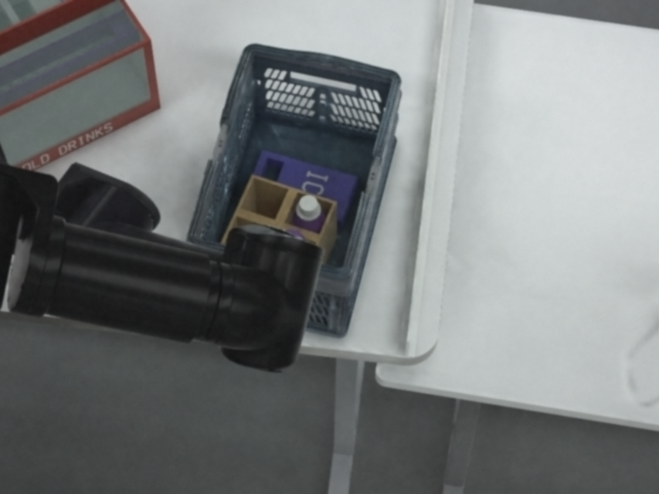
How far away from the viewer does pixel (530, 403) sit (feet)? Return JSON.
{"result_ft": 7.2}
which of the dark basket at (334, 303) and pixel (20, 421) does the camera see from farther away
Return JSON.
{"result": "pixel (20, 421)"}
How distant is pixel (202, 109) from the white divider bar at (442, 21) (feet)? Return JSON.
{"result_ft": 1.2}
